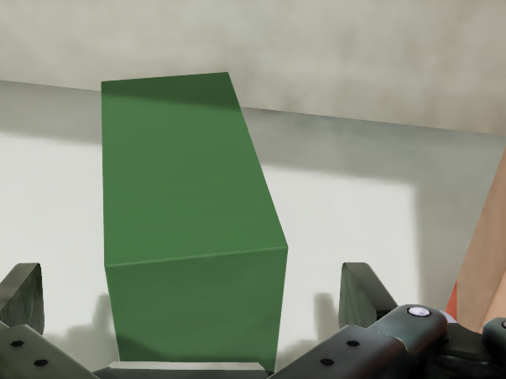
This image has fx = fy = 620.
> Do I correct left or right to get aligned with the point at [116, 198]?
To bring the tool in line with the point at [116, 198], nudge it left.
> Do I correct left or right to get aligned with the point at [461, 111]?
To bring the tool in line with the point at [461, 111], nudge it right.
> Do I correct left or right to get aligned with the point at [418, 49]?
To bring the tool in line with the point at [418, 49], nudge it right.
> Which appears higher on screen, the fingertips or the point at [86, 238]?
In the image, the point at [86, 238] appears higher than the fingertips.
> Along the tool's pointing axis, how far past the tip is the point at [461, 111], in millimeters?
To be level with the point at [461, 111], the gripper must still advance 207 millimeters.
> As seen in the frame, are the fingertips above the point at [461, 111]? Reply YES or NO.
NO.
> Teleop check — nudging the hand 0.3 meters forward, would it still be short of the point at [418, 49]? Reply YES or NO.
NO
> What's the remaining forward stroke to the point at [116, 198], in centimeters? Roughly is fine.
Ignoring sideways offset, the point at [116, 198] is ahead of the fingertips along the gripper's axis by 3 centimeters.
